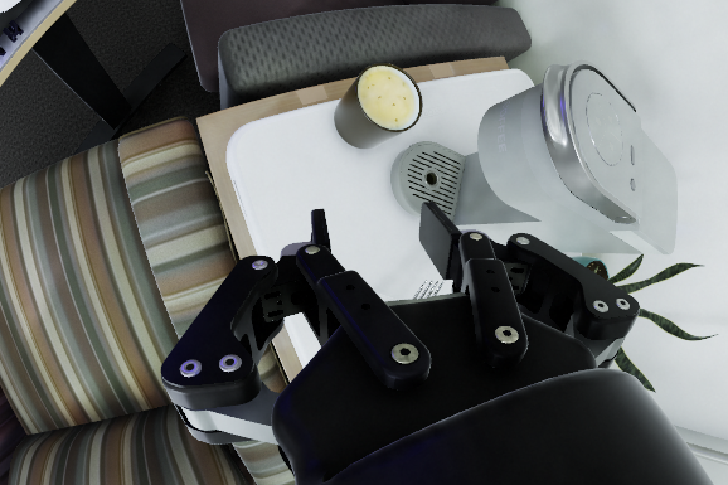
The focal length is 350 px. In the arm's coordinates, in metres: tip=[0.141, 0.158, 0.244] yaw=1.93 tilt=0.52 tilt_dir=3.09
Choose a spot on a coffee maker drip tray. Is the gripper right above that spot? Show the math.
Coffee maker drip tray: at (409, 209)
Where the gripper would land: (286, 231)
Offset right in the picture ≈ 0.168 m
Offset up in the picture ≈ 0.018 m
Picture right, in the arm's axes = (cos(yaw), sin(yaw)) = (cos(1.93), sin(1.93)) = (-0.352, 0.936)
Picture up, in the arm's axes = (-sin(yaw), cos(yaw)) = (-0.936, -0.352)
Move = offset right × picture right + offset up × picture up = 0.168 × (-0.352, 0.936) + 0.018 × (-0.936, -0.352) = (-0.076, 0.151) m
Target = tip + move = (0.141, 0.158) + (-0.076, 0.151) = (0.065, 0.309) m
Distance to move = √((-0.076)² + 0.151²) = 0.169 m
Lined up (within 0.02 m)? 0.169 ≥ 0.02, so no
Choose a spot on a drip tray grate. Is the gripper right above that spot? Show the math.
Drip tray grate: at (431, 182)
Where the gripper would land: (286, 231)
Offset right in the picture ≈ 0.208 m
Offset up in the picture ≈ 0.056 m
Picture right, in the arm's axes = (cos(yaw), sin(yaw)) = (cos(1.93), sin(1.93)) = (-0.352, 0.936)
Picture up, in the arm's axes = (-sin(yaw), cos(yaw)) = (-0.936, -0.352)
Move = offset right × picture right + offset up × picture up = 0.208 × (-0.352, 0.936) + 0.056 × (-0.936, -0.352) = (-0.126, 0.175) m
Target = tip + move = (0.141, 0.158) + (-0.126, 0.175) = (0.015, 0.333) m
Distance to move = √((-0.126)² + 0.175²) = 0.216 m
Lined up (within 0.02 m)? 0.216 ≥ 0.02, so no
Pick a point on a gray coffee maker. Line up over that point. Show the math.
Gray coffee maker: at (522, 170)
Where the gripper would land: (286, 231)
Offset right in the picture ≈ 0.153 m
Offset up in the picture ≈ 0.033 m
Picture right, in the arm's axes = (cos(yaw), sin(yaw)) = (cos(1.93), sin(1.93)) = (-0.352, 0.936)
Picture up, in the arm's axes = (-sin(yaw), cos(yaw)) = (-0.936, -0.352)
Move = offset right × picture right + offset up × picture up = 0.153 × (-0.352, 0.936) + 0.033 × (-0.936, -0.352) = (-0.085, 0.132) m
Target = tip + move = (0.141, 0.158) + (-0.085, 0.132) = (0.056, 0.290) m
Distance to move = √((-0.085)² + 0.132²) = 0.157 m
Lined up before the move (within 0.02 m)? 0.157 ≥ 0.02, so no
